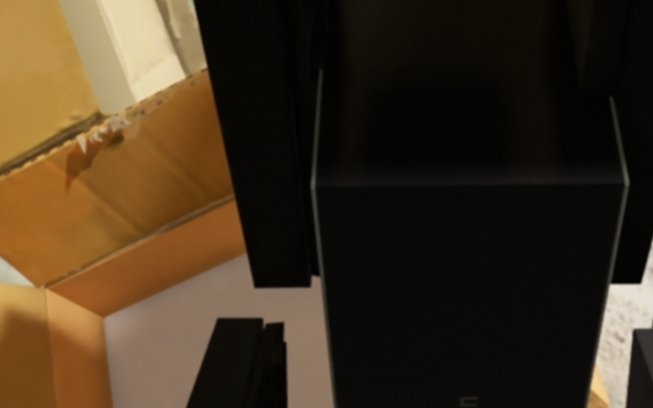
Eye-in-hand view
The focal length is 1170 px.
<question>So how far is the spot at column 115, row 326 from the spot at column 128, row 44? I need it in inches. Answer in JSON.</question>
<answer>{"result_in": 5.5}</answer>
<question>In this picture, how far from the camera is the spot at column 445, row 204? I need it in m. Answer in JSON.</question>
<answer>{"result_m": 0.108}</answer>
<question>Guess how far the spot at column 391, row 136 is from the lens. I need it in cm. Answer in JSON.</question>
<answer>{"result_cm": 11.1}</answer>
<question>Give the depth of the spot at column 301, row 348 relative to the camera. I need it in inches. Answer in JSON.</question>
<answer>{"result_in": 18.5}</answer>
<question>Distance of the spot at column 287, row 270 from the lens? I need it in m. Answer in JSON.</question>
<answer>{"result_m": 0.132}</answer>
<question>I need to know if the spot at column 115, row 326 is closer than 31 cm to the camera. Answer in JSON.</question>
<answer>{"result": false}</answer>
